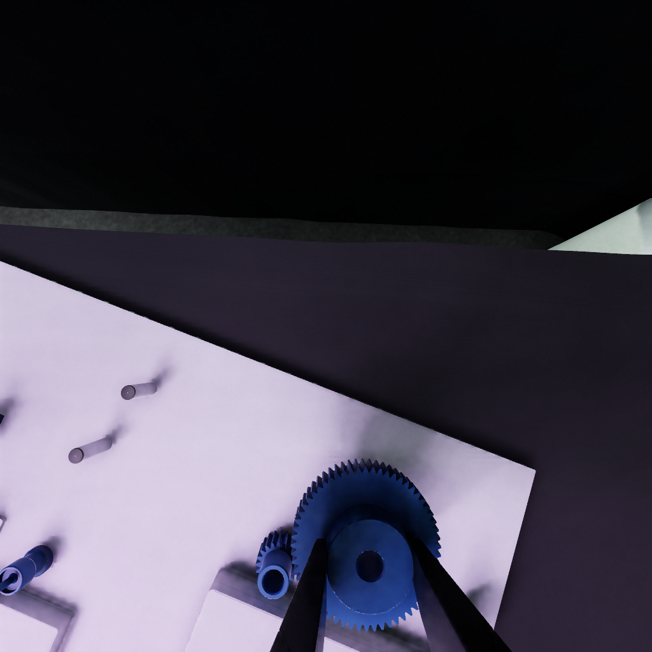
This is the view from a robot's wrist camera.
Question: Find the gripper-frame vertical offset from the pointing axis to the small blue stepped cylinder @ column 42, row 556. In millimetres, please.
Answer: 40 down

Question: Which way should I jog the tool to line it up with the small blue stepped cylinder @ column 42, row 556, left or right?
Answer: left

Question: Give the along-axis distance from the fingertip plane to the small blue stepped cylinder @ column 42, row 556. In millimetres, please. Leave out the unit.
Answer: 29

